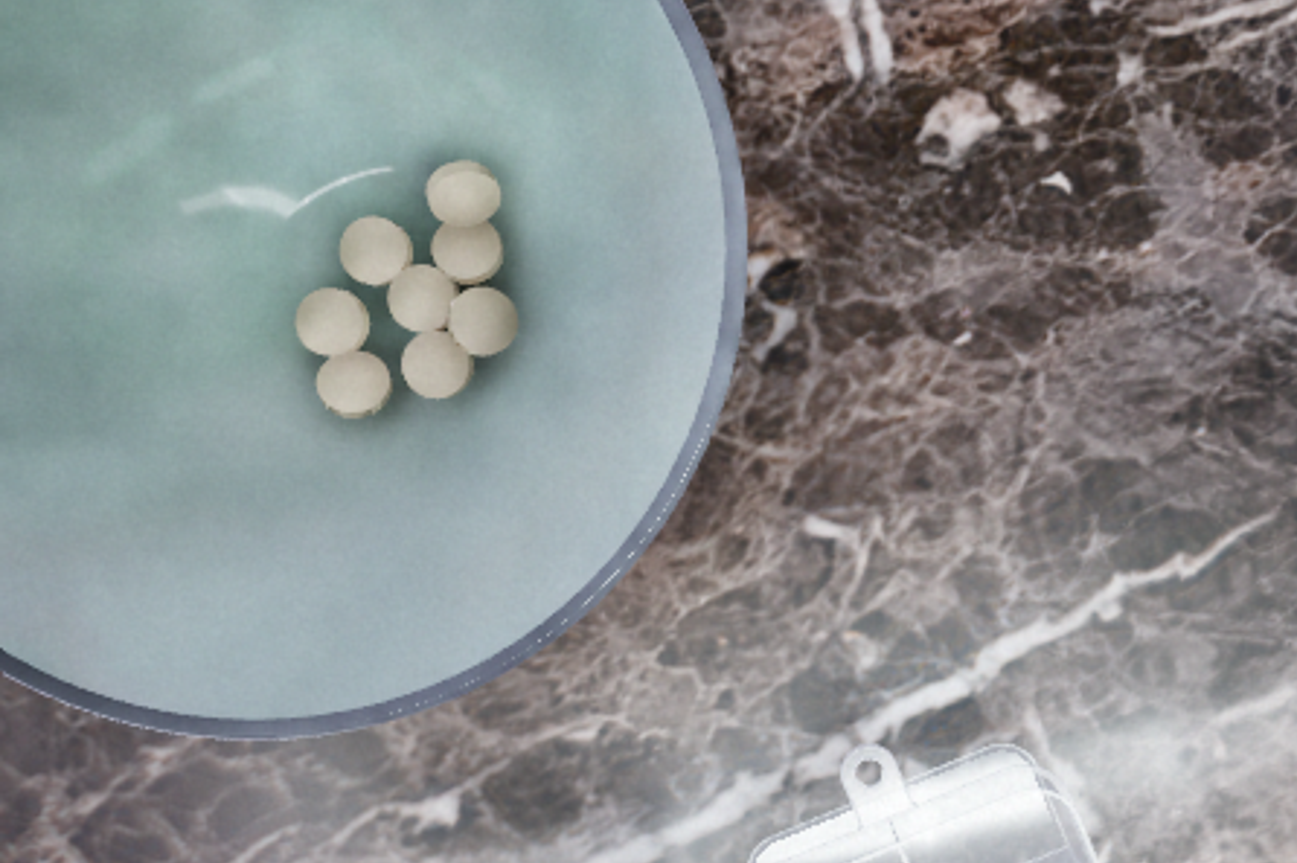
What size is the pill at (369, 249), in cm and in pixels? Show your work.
Real size ≈ 1.2 cm
Opposite edges: (340, 249), (412, 249)
Apparent size = 412 - 340 = 72 px
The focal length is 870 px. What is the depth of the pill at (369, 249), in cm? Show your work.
Distance = focal length × real size / apparent size = 870 × 1.2 / 72 = 14.5 cm
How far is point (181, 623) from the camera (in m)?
0.122
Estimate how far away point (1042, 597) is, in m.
0.174
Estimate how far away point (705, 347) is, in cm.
11.1
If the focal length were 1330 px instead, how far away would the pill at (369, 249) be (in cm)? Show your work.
Distance = focal length × real size / apparent size = 1330 × 1.2 / 72 = 22.2 cm
